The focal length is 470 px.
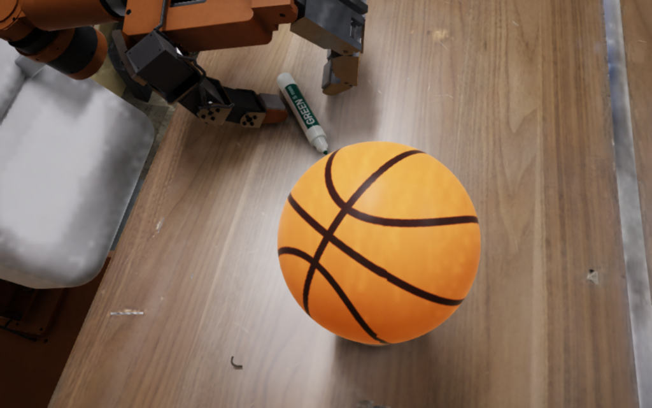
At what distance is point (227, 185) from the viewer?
47.7 centimetres

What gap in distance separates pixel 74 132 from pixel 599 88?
27.28 inches

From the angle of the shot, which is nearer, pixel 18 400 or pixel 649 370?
pixel 649 370

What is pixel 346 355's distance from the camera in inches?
15.44

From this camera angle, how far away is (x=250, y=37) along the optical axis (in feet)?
1.248

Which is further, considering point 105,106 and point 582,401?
point 105,106

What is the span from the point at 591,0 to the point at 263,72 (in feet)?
1.284

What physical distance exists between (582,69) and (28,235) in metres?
0.715

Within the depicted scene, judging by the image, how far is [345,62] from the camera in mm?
422

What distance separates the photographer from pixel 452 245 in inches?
8.90

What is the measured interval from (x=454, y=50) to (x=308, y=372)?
380 mm

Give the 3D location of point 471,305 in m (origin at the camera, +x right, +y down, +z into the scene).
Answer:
(0.125, 0.087, 0.401)

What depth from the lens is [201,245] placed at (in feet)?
1.475

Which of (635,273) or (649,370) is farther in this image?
(635,273)

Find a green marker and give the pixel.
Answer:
[311,134]

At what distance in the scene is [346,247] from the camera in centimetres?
22.0

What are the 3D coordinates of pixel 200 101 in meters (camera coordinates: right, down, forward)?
(-0.112, -0.092, 0.419)

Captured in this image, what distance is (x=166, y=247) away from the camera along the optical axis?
0.452m

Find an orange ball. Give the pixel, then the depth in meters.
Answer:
[385, 234], 0.217 meters
